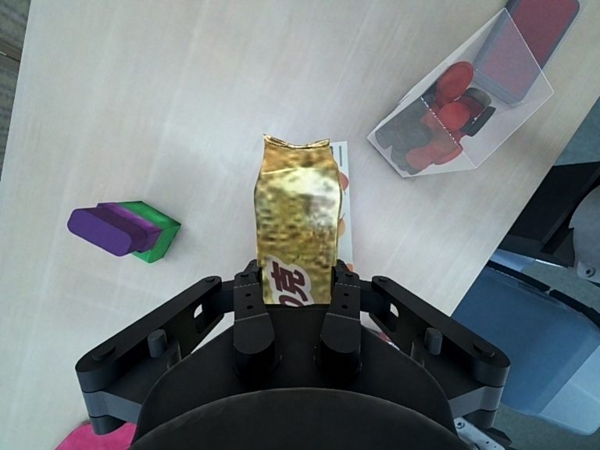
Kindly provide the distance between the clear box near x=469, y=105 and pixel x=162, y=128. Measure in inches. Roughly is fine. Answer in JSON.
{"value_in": 13}

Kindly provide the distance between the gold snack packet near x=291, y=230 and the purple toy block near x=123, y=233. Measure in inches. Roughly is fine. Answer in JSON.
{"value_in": 7}

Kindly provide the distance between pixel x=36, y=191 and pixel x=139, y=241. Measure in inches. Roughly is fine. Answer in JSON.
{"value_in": 8}

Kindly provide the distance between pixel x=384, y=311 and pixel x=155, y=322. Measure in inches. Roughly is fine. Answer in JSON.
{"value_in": 4}

